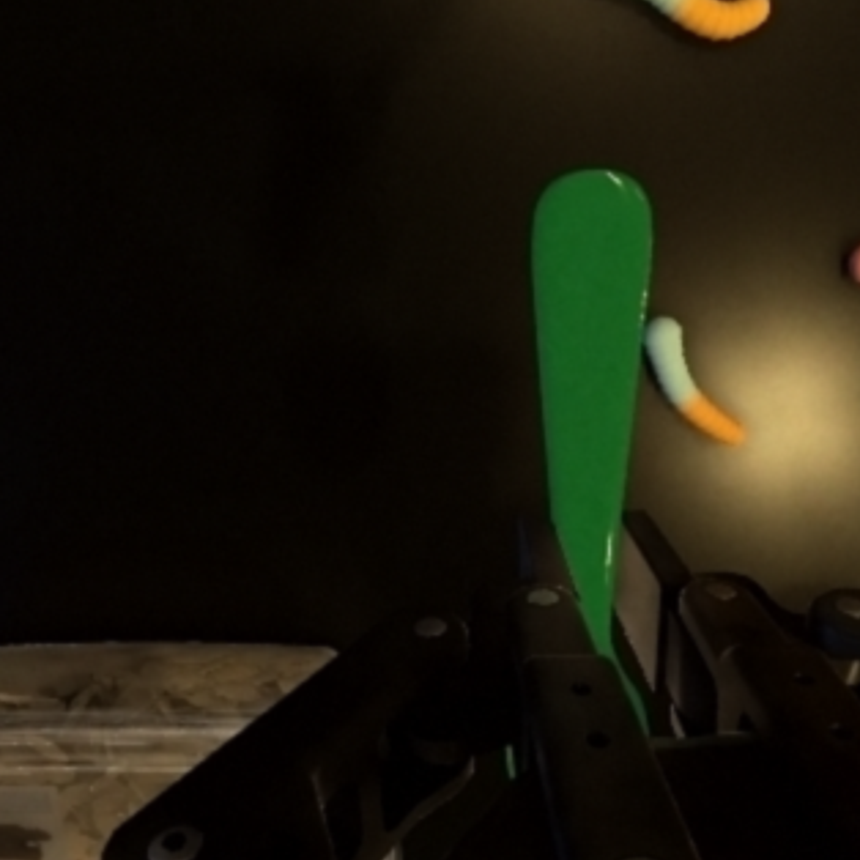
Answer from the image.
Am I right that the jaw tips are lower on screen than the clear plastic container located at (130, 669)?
No

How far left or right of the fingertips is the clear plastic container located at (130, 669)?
Left by 14.4 centimetres

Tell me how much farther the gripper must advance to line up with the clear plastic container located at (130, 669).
Around 9.4 centimetres

